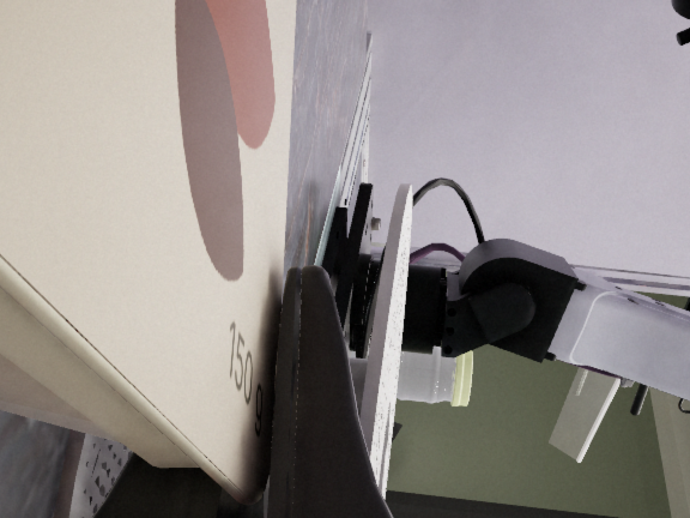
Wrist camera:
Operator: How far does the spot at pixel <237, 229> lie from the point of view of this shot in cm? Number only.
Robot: 7.6
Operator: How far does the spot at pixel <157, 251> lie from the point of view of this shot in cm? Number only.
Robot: 5.0
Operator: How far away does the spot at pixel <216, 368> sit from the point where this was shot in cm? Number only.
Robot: 6.6
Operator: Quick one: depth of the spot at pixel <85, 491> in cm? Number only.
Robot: 17.7
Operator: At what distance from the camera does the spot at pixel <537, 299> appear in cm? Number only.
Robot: 50.8
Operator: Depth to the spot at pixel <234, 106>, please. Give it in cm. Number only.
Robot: 7.6
